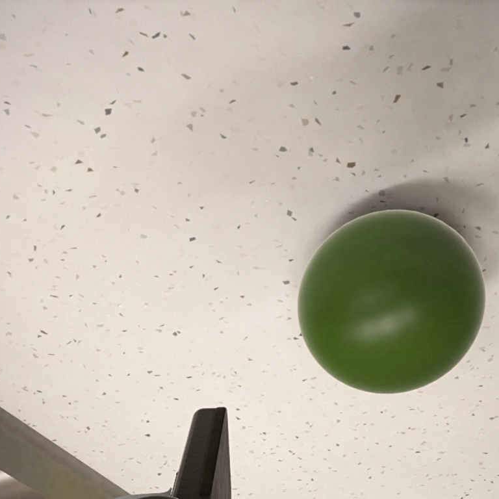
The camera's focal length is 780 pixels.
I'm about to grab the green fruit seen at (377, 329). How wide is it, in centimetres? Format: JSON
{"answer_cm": 6.1}
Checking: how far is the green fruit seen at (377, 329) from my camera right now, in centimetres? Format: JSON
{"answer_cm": 23.2}
